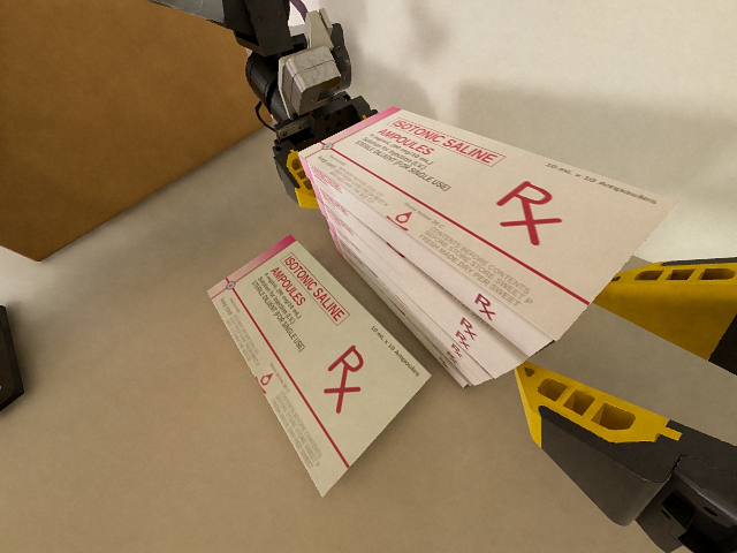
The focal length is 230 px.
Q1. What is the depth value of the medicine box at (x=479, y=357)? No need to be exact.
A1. Roughly 14 cm.

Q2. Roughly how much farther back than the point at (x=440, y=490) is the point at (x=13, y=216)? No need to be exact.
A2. About 15 cm further away.

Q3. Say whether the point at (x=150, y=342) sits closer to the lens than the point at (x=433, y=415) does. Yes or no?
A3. no

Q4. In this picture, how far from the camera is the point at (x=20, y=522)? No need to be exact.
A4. The camera is 20 cm from the point at (x=20, y=522).

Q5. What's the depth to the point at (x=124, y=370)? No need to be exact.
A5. Approximately 26 cm.

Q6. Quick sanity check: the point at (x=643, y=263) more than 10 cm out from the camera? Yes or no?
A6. yes

